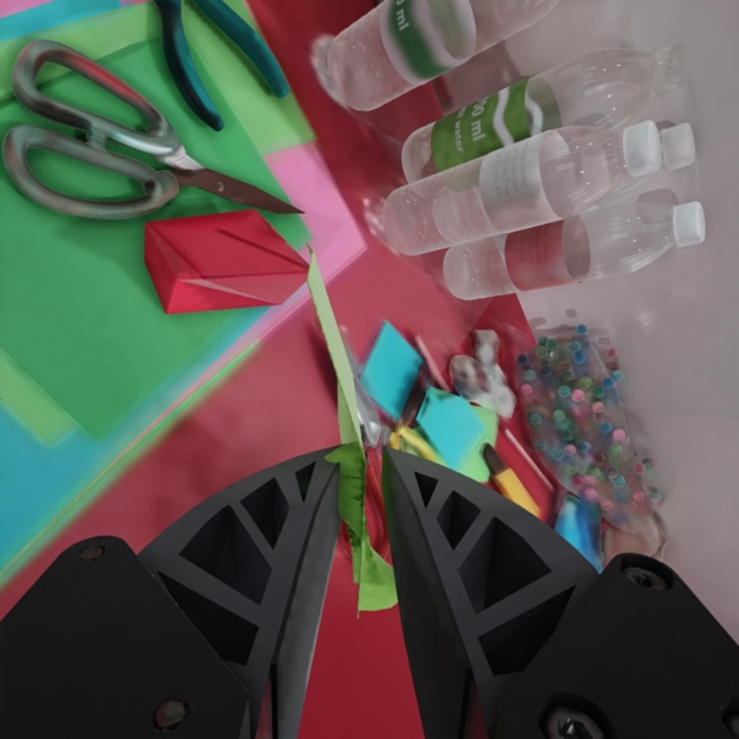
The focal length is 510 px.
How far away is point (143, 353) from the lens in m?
0.30

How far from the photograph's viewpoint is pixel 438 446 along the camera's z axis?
50.3 cm

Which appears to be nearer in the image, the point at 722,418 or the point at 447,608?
the point at 447,608

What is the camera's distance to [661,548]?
0.76m

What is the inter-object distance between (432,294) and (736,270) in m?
0.27

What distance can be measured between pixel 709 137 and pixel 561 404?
32.3cm

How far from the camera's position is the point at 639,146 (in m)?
0.32

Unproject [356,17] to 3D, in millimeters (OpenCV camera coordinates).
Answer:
(-11, -309, 449)

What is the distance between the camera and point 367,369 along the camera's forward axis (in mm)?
438

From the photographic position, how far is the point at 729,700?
0.04 m

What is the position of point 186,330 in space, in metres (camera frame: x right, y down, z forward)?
(-0.115, -0.024, 0.322)

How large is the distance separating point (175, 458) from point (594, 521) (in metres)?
0.61

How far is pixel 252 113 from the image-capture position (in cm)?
36.5

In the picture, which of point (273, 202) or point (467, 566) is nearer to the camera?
point (467, 566)

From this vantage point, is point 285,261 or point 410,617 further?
point 285,261

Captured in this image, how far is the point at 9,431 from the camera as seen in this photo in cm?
25.5

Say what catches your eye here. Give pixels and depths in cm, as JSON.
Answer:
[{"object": "colored beads", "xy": [592, 444], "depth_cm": 65.2}, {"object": "bottle", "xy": [513, 182], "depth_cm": 36.6}, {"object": "grey scissors", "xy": [159, 187], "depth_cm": 30.1}, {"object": "teal handled pliers", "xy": [169, 18], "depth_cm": 30.8}]

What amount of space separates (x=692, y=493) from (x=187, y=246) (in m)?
0.69
